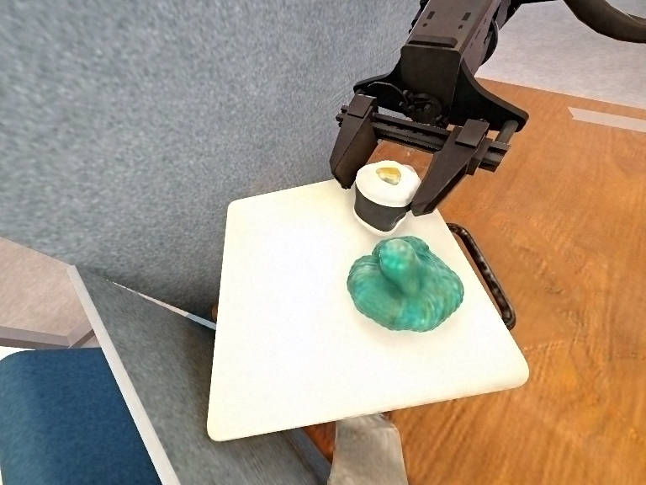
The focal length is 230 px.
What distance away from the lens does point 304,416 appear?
106 millimetres

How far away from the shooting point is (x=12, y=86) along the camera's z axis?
9.7cm

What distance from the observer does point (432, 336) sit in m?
0.116

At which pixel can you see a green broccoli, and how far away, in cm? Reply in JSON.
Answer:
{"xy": [404, 302], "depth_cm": 10.2}

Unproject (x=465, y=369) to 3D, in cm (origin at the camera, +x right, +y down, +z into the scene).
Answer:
(6.7, 6.0, 10.7)

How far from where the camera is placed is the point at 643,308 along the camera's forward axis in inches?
7.81

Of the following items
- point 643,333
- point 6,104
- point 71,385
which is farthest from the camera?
point 71,385

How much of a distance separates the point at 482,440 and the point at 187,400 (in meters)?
0.208

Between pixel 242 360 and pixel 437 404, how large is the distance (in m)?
0.163

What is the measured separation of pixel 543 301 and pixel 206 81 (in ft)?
1.086

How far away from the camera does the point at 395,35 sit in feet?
0.868

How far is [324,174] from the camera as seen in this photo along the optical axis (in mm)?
301

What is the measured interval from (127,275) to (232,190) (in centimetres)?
10.5

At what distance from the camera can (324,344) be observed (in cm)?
12.1

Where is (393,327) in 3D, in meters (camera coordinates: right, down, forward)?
(0.032, 0.039, 0.103)

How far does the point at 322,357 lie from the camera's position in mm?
118

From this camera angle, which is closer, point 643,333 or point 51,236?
point 51,236

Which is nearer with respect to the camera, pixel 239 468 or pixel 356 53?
pixel 239 468
